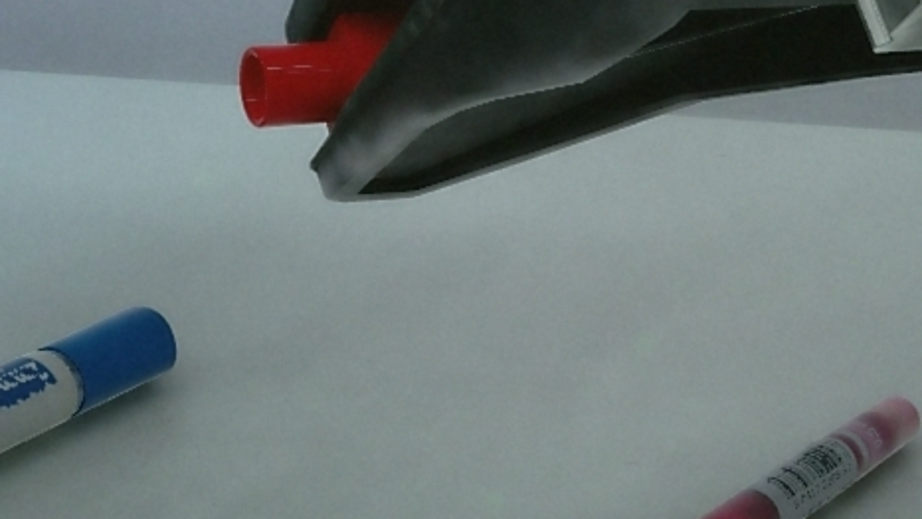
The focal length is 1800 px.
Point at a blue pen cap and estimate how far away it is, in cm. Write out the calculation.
Position in the image: (105, 343)
Edge pixels: (97, 323), (129, 390)
Apparent size = sqrt((129 - 97)**2 + (390 - 323)**2) = 74 px
True size ~ 1.5 cm
Distance = focal length * true size / apparent size = 1800 * 1.5 / 74 = 36.5 cm
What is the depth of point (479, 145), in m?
0.210
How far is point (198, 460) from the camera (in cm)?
34.0
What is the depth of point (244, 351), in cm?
40.6
